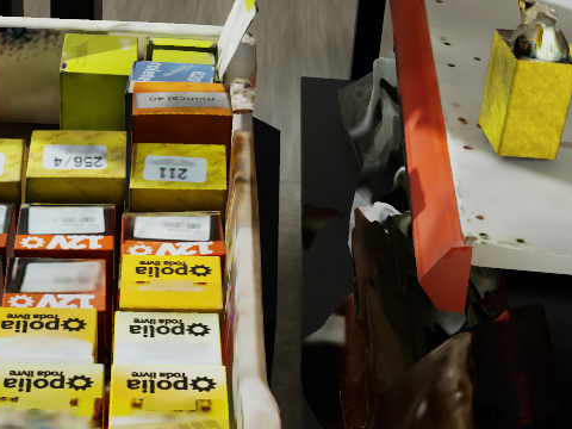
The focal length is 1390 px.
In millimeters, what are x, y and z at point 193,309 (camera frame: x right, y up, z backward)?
(-48, -50, -727)

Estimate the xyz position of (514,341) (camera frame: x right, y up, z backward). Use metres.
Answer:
(0.190, -0.106, -1.158)

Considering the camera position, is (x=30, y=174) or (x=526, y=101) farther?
(x=526, y=101)

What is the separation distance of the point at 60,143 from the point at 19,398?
0.759 ft

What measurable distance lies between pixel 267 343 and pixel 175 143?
68.9 centimetres

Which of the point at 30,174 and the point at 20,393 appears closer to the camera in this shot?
the point at 20,393

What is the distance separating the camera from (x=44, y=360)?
26.77 inches

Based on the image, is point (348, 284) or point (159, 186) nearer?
point (159, 186)

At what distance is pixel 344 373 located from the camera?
4.826 ft

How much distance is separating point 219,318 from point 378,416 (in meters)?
0.501

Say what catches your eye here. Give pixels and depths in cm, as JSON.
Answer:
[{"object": "open yellow box", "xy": [521, 105], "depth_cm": 99.3}, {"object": "black orange box", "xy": [53, 279], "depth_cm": 74.5}]

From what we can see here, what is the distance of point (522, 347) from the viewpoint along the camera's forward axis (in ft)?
3.753

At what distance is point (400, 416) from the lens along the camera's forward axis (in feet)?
3.862

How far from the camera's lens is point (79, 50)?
101.9 cm

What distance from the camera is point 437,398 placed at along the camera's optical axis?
1130 millimetres

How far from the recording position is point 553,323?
62.51 inches

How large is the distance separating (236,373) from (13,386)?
11.5cm

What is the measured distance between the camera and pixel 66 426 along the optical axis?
2.081 ft
